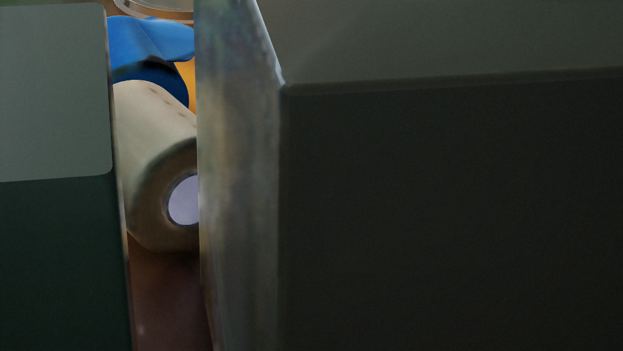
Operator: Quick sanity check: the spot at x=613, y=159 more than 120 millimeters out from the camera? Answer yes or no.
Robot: Yes
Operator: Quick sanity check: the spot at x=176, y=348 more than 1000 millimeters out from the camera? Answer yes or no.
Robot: No
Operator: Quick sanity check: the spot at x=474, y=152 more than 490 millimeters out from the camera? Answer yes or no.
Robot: No
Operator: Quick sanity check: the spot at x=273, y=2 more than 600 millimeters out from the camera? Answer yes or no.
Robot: No
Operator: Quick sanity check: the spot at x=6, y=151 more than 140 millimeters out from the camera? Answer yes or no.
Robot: Yes
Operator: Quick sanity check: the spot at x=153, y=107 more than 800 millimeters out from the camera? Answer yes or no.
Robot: No
